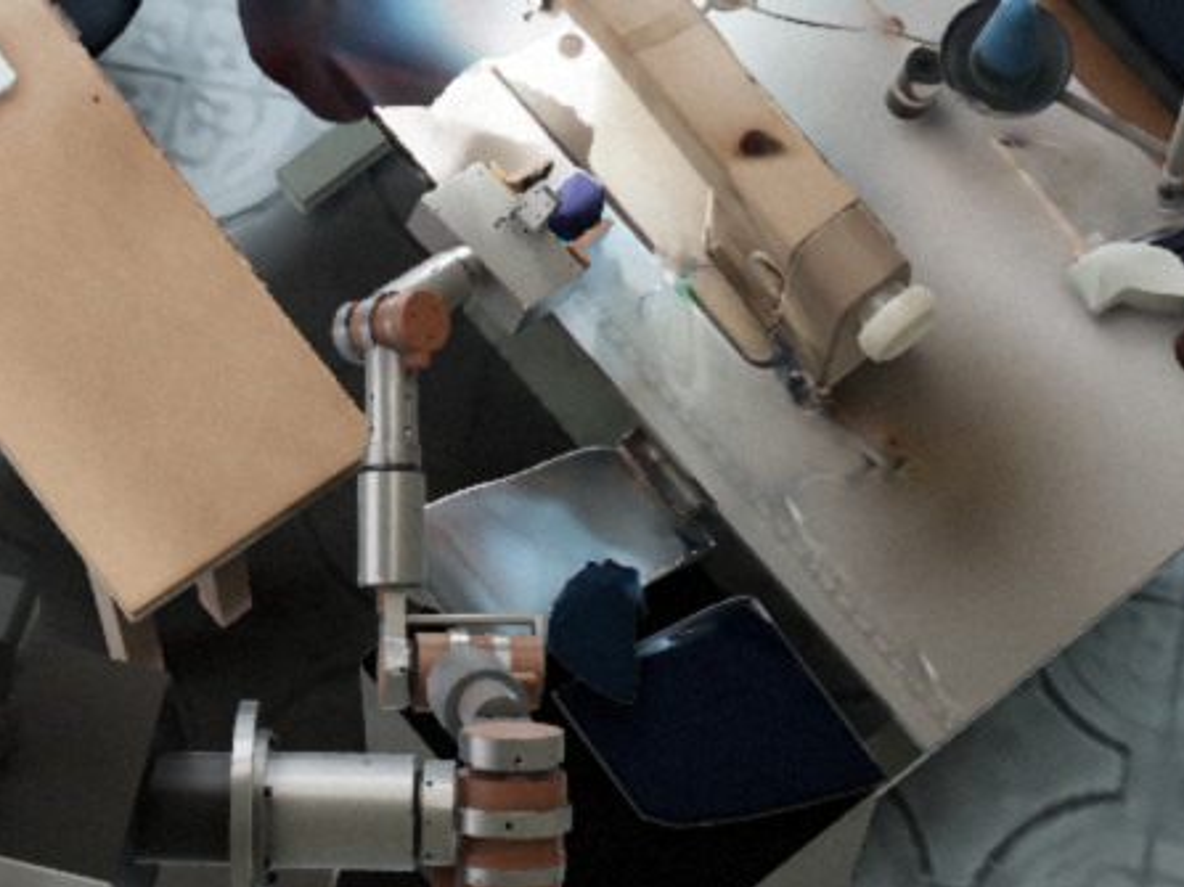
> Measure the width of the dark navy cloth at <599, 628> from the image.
0.3 feet
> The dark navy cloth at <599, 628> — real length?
0.4 feet
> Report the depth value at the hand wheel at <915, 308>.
14.0 feet
